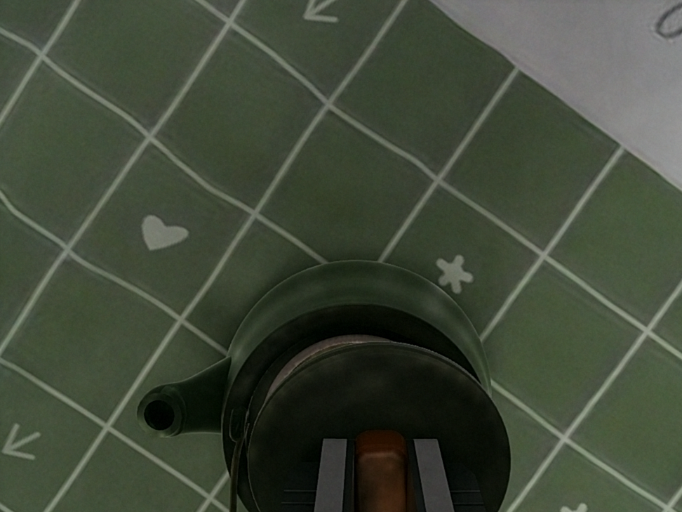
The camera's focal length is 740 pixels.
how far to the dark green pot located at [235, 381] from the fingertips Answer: 7.0 centimetres
